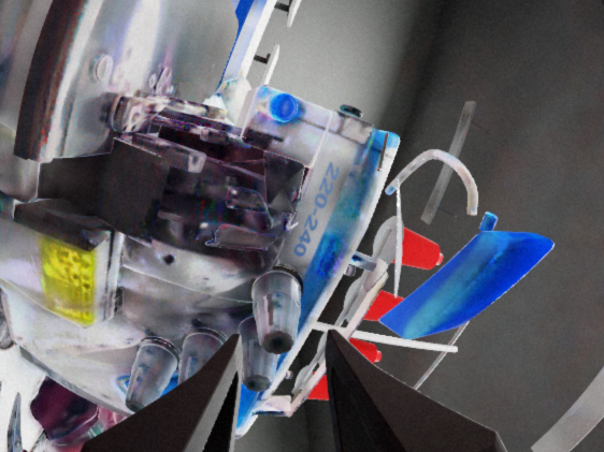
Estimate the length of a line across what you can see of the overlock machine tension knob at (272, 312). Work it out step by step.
True span ~ 2.2 cm
Edges: (252, 312), (300, 312)
Span in pixels = 300 - 252 = 48 px
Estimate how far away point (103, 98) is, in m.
0.096
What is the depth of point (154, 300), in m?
0.146
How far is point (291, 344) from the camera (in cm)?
11.0
